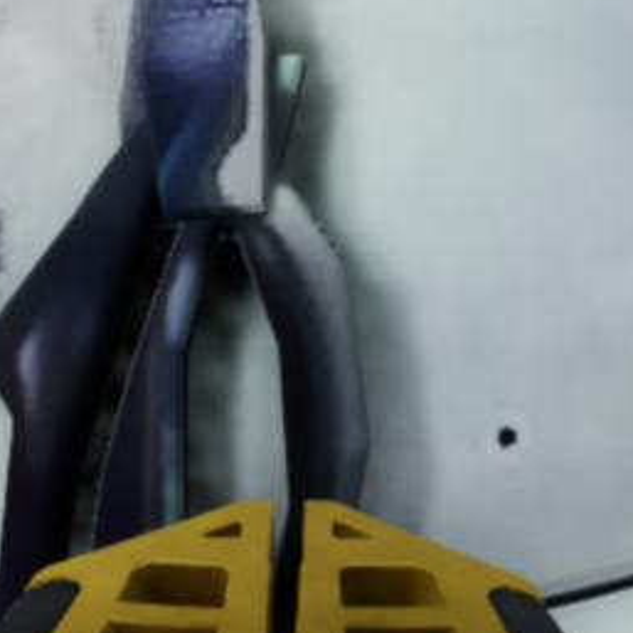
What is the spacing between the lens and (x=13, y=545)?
92 mm

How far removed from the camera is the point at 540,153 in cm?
12.3

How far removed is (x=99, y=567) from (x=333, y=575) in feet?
0.08

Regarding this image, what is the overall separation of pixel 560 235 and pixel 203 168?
68mm

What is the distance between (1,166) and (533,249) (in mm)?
106

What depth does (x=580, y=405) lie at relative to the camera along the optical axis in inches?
4.41

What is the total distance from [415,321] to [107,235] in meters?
0.06

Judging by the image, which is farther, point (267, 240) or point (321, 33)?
point (321, 33)

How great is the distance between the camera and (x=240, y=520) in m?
0.08

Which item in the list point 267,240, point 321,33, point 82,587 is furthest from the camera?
point 321,33

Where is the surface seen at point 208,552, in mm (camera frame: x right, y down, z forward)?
(-12, 27, 70)

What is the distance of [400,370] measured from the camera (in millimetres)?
112

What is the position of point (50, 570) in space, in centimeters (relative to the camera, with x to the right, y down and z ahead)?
(-2.9, 2.7, 6.2)

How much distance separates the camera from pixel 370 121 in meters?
0.12

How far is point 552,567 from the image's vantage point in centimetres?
10.5

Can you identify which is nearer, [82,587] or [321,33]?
[82,587]

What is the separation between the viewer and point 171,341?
0.10 m

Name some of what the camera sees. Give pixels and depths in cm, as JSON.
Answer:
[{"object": "black scissors", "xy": [210, 3], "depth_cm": 11.3}]
